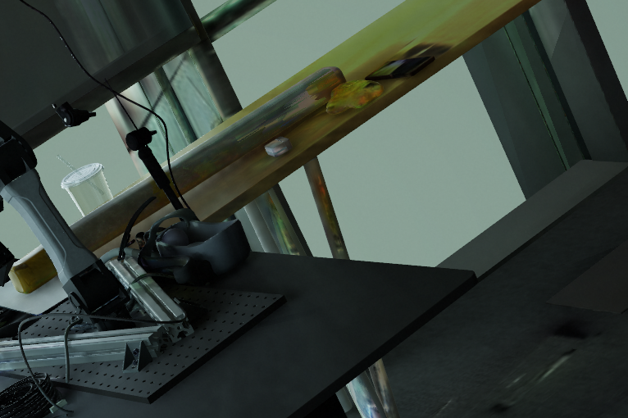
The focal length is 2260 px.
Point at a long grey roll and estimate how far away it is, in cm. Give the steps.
Pixel: (264, 126)
Endpoints: (249, 113), (266, 140)
Span in the image = √((266 − 249)² + (140 − 113)²) = 32 px
Physical span ≈ 6.8 cm
Depth = focal length × physical span / span in the image = 2260 × 6.8 / 32 = 480.2 cm
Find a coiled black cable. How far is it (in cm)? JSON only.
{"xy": [24, 387], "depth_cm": 379.9}
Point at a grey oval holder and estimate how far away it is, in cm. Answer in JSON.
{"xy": [211, 248], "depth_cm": 391.5}
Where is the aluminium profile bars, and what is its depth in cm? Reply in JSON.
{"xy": [105, 343], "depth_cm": 376.2}
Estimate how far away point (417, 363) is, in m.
5.125
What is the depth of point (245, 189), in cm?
444.9
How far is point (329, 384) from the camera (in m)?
3.326
